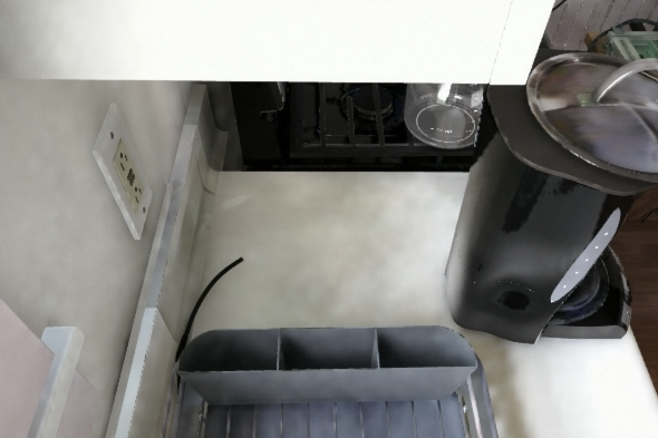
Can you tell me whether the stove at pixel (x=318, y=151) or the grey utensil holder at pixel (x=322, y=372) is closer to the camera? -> The grey utensil holder.
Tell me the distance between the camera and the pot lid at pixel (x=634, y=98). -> 50 cm.
